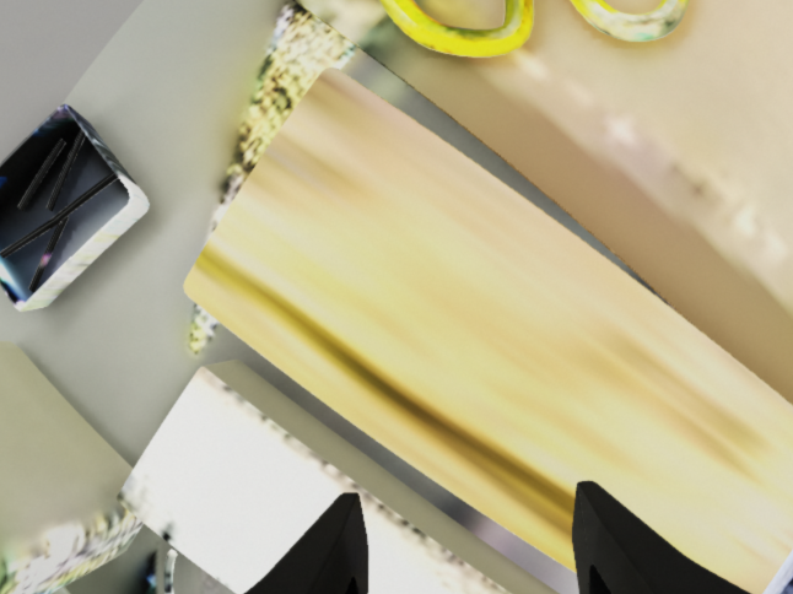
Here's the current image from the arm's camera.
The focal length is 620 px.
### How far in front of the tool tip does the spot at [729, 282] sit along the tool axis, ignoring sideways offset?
8.5 cm

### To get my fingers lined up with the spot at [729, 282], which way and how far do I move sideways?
right 8.5 cm

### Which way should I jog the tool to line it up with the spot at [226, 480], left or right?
left

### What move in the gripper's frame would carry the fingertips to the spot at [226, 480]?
left 6.5 cm; down 2.9 cm; forward 4.4 cm

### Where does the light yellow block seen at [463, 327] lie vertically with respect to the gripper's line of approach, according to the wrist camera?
up 0.9 cm

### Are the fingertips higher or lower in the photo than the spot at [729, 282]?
lower

